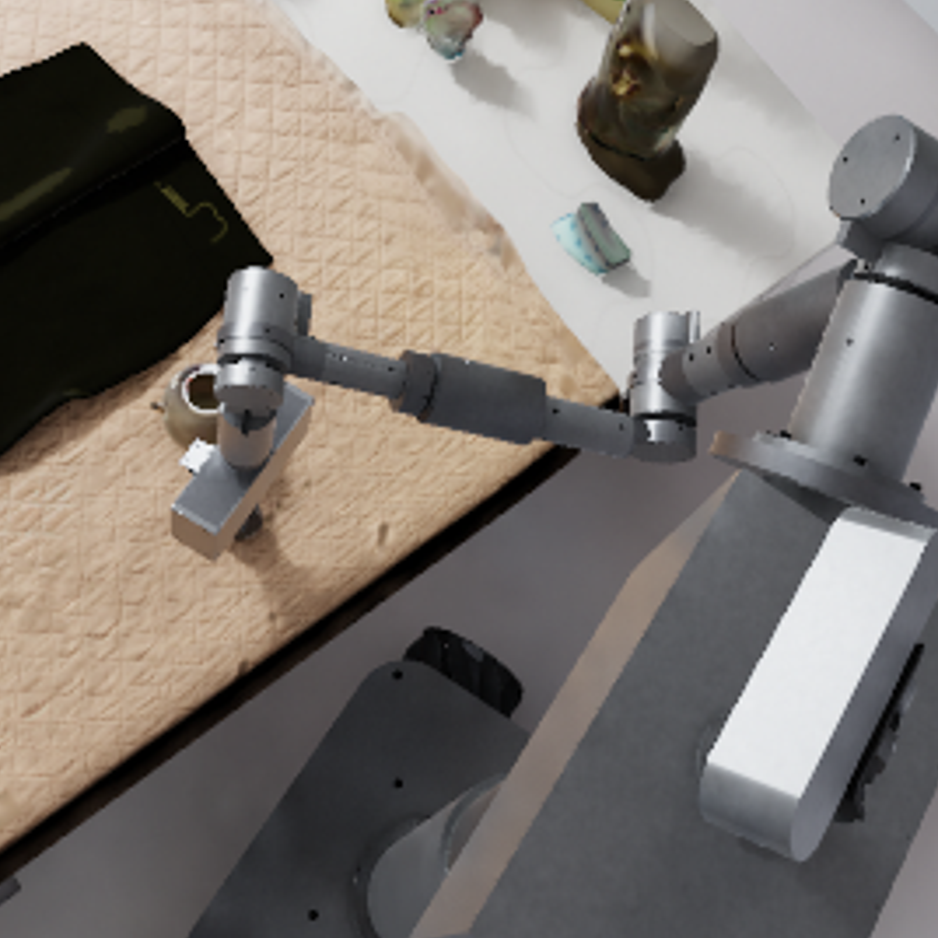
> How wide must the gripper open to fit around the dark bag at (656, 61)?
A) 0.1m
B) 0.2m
A
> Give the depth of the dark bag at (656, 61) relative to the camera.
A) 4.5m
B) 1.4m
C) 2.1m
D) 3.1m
B
